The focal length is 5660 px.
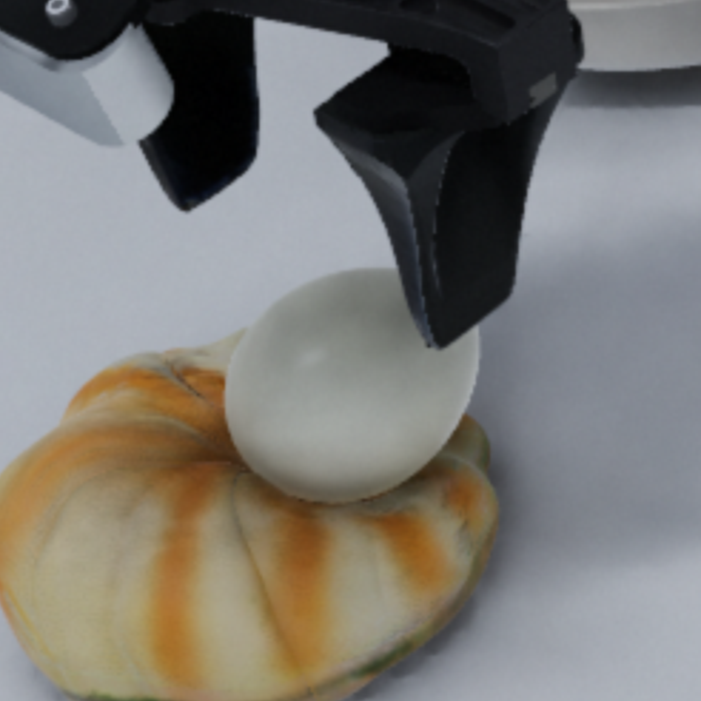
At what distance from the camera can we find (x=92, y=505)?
1.18m

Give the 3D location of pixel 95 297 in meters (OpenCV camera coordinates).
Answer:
(-0.059, -0.012, 1.318)

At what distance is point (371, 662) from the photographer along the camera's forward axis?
3.851ft

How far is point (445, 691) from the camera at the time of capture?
1171 mm

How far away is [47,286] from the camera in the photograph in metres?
1.33

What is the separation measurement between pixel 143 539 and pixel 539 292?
13.0 centimetres

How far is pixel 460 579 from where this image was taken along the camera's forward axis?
1179mm

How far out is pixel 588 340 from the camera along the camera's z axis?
1241 mm

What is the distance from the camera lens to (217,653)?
1168mm

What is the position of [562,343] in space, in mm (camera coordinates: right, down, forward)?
(47, -2, 1244)

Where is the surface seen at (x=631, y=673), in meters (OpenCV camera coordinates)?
(0.057, 0.066, 1.155)

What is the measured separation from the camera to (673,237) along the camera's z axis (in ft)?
4.13

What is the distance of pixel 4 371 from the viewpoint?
1.31m
